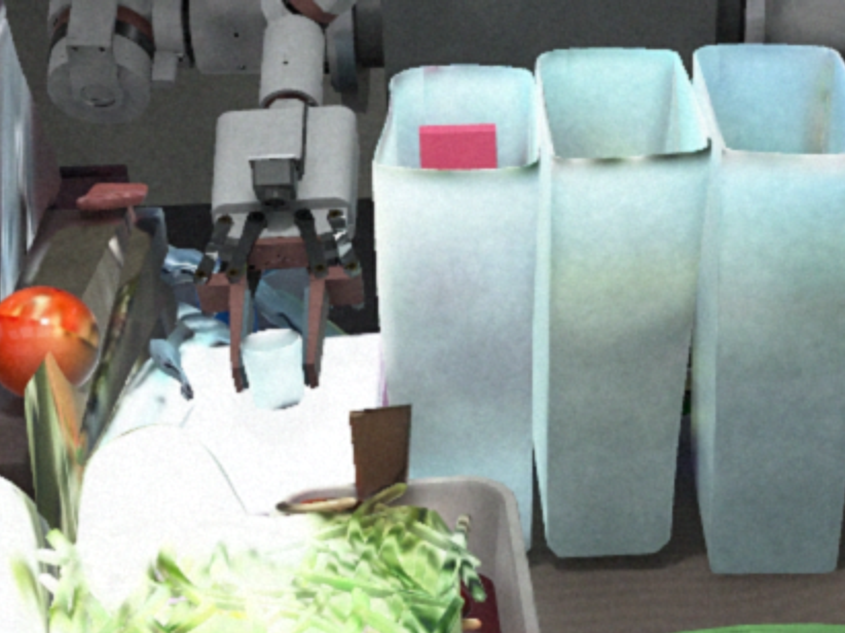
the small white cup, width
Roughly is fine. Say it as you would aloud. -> Three centimetres.
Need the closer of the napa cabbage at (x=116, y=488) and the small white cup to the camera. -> The napa cabbage.
